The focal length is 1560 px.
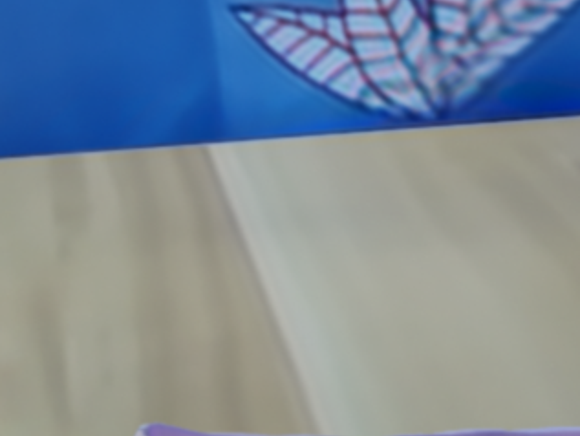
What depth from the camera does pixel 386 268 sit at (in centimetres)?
48.1

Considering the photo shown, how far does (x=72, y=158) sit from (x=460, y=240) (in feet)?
0.542

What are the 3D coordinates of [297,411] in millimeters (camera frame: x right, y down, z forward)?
(2, 49, 394)

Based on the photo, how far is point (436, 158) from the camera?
22.78 inches

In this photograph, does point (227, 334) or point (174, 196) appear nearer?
point (227, 334)

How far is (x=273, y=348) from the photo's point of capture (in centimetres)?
42.9

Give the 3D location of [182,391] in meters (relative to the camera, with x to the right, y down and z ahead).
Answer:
(-0.028, 0.045, 0.406)

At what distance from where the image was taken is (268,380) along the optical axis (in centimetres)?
41.1

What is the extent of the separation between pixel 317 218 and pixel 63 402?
0.478 ft

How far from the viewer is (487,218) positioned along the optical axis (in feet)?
1.701

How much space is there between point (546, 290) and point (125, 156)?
19.3 cm

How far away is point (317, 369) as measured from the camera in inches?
16.39

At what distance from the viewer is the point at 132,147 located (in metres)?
0.600

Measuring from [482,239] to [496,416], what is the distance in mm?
122

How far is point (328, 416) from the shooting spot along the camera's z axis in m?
0.391

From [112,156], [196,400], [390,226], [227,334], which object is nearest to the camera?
[196,400]

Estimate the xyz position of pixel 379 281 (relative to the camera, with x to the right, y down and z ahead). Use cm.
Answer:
(2.7, 1.9, 47.1)

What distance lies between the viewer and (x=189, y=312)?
45.3 centimetres

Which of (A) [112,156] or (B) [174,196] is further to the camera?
(A) [112,156]

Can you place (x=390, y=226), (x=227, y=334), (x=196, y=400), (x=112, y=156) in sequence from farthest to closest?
(x=112, y=156) > (x=390, y=226) > (x=227, y=334) > (x=196, y=400)

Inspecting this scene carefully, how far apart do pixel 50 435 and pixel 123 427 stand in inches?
0.71

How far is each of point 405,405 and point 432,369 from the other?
22 millimetres
